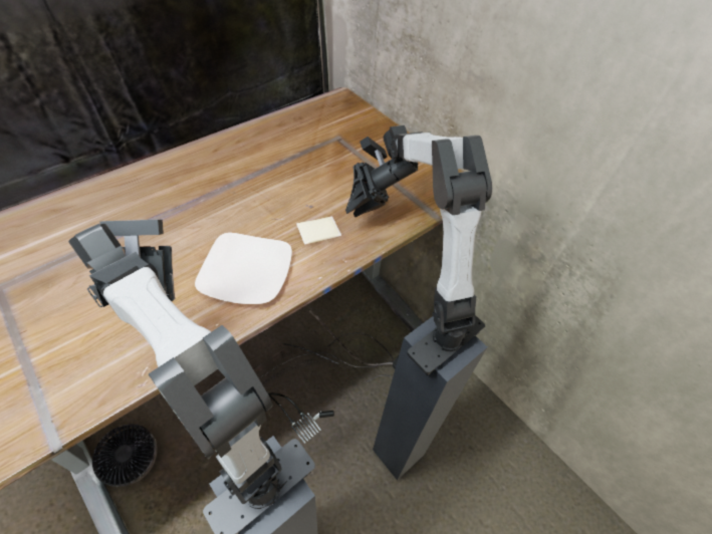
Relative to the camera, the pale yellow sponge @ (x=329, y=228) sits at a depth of 4 feet.
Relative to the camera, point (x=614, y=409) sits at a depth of 5 feet.
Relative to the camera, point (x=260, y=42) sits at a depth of 5 feet.
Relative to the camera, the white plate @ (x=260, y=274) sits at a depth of 4 feet.
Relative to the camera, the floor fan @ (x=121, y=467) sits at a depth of 5 feet.
